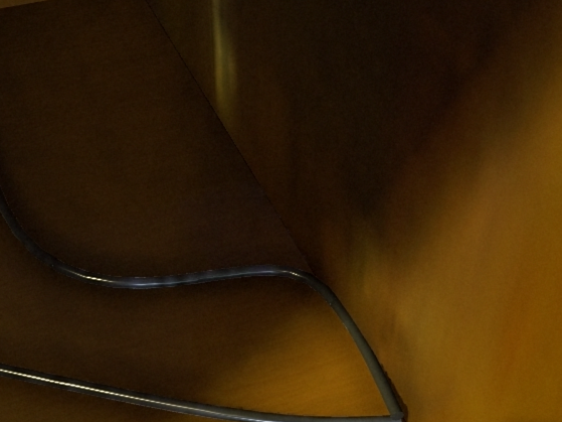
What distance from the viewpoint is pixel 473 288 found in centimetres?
19.4

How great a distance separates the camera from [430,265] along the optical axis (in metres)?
0.21

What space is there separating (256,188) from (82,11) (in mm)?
146

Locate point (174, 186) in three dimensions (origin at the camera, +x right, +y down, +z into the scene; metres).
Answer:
(-0.037, -0.008, 0.321)

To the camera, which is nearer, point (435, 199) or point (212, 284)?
point (435, 199)

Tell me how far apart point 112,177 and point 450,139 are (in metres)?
0.17

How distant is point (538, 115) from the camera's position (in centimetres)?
15.8

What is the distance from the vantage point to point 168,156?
0.33 m

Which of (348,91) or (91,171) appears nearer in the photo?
(348,91)

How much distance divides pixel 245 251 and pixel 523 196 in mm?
142

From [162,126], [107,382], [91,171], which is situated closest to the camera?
[107,382]

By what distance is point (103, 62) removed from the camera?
0.38 metres

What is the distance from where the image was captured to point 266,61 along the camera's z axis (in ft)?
0.93

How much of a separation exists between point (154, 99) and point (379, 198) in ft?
0.52

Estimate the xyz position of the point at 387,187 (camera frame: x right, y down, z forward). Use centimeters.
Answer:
(2.6, -0.6, 22.3)

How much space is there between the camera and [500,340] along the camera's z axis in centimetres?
18.9

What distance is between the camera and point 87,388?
0.819 ft

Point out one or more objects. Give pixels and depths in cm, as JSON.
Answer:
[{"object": "thin cord", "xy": [13, 371], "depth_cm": 25.3}]
